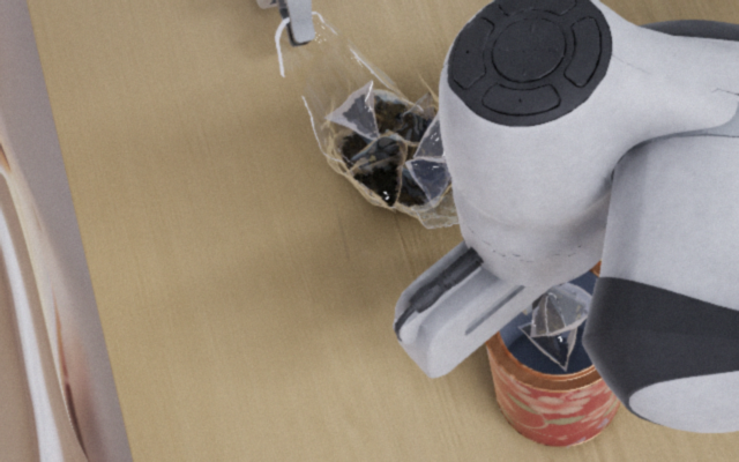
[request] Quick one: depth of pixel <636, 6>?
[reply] around 107.1 centimeters
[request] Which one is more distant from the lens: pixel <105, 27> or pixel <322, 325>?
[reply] pixel <105, 27>
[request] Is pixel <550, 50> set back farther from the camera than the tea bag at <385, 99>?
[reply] nope
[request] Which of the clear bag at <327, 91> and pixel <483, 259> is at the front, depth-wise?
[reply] pixel <483, 259>
